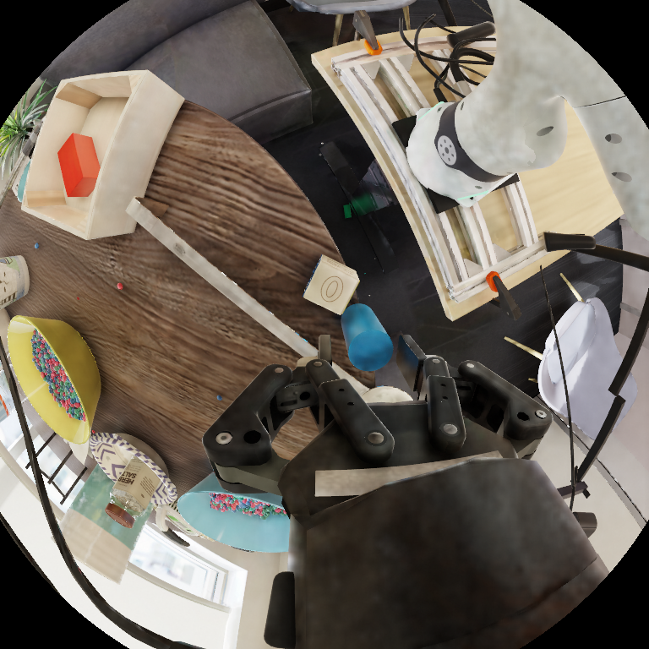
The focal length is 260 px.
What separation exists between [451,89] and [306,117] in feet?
2.749

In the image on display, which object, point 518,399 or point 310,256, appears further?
point 310,256

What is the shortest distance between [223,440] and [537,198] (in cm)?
66.7

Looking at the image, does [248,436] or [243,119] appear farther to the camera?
[243,119]

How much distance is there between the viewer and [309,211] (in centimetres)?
18.7

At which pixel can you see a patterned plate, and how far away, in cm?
[113,457], 27.4 cm

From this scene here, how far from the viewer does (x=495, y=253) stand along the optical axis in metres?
0.402

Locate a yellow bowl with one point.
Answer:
(65,336)

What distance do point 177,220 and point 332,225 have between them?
1.038 m

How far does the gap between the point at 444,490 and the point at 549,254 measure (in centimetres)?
66.4

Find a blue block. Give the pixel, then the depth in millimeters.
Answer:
[372,339], 159 millimeters

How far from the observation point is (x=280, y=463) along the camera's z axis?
0.077 meters

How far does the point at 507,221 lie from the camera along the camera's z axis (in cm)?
41.1

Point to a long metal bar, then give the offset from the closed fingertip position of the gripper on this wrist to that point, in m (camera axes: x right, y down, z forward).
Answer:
(149, 222), offset (-0.151, -0.087, -0.027)

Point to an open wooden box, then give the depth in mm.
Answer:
[146, 111], 113 mm

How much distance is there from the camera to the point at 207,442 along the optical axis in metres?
0.073

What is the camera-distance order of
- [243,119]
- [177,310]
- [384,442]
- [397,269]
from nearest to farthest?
[384,442]
[177,310]
[243,119]
[397,269]

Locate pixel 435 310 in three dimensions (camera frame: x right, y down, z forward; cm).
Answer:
(59.0, -7.4, 129.9)

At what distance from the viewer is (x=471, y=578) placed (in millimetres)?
19

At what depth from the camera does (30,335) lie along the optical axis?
7.16 inches

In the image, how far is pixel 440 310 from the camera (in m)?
1.300

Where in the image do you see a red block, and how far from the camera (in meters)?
(82, 176), 0.128 meters

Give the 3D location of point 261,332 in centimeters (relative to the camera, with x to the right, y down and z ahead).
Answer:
(-5.4, 0.7, 22.1)
